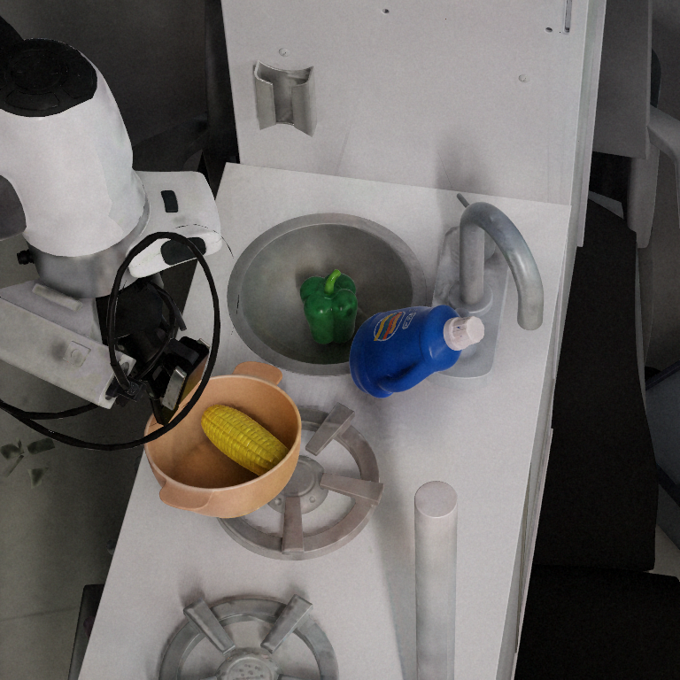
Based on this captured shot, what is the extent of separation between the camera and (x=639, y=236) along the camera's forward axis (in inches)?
91.51

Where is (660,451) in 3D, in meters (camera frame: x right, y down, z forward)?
(0.381, 0.132, 2.508)

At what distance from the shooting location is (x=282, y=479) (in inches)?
61.65

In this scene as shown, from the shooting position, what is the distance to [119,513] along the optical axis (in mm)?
2652

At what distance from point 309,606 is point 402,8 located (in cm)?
46.4

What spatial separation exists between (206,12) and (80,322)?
2.426 ft

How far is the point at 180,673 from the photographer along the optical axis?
5.095 feet

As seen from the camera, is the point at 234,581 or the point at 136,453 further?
the point at 136,453

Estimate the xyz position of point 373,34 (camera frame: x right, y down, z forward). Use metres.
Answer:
(0.026, -0.240, 1.662)

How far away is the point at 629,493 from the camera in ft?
6.936

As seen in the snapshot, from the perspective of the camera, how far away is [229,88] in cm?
213.6

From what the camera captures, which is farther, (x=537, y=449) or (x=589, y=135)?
(x=589, y=135)

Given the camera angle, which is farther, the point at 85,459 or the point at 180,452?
the point at 85,459

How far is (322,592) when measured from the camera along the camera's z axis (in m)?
1.589

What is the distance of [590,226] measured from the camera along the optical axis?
7.547 ft

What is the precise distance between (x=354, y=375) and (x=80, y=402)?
3.738ft

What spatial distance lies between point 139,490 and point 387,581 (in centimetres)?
20.9
